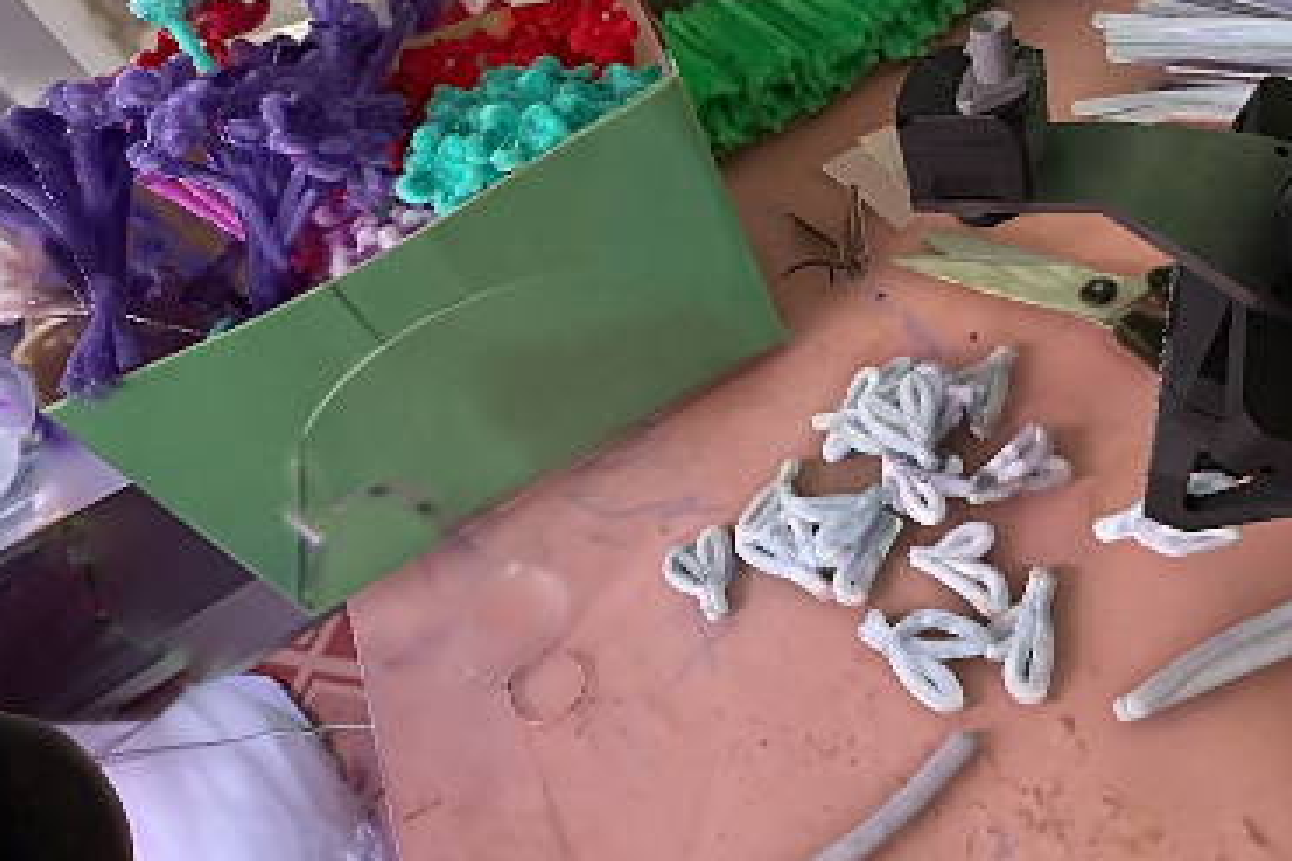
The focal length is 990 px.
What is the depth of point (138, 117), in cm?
34.6
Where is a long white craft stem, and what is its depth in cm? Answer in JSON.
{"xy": [1136, 99], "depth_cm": 46.5}
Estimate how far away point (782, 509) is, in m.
0.37
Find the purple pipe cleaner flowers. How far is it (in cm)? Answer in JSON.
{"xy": [36, 166], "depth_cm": 34.6}
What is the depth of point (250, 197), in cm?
35.3
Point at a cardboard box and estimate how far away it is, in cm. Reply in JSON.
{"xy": [551, 355], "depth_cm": 39.3}
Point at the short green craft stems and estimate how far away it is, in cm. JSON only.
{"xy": [786, 47], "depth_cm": 54.7}
